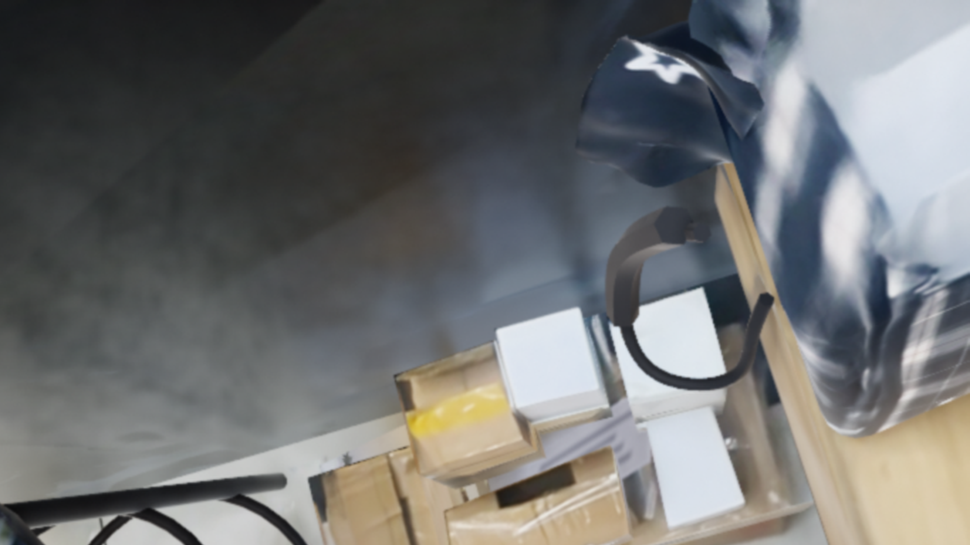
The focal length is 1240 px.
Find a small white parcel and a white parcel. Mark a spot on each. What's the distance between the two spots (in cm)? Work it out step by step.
Small white parcel: pixel (696, 479), depth: about 127.5 cm
White parcel: pixel (573, 381), depth: about 118.2 cm
Offset across the image: about 17.3 cm
Depth offset = 127.5 - 118.2 = 9.3 cm
Total distance = sqrt(offset across the image^2 + depth offset^2) = sqrt(17.3^2 + 9.3^2) = 19.6 cm
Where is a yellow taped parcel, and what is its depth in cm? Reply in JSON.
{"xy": [475, 433], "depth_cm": 120.3}
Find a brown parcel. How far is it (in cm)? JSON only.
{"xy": [563, 498], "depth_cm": 123.5}
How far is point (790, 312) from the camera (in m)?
0.595
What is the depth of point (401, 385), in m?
1.228
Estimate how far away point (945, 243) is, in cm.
56.0
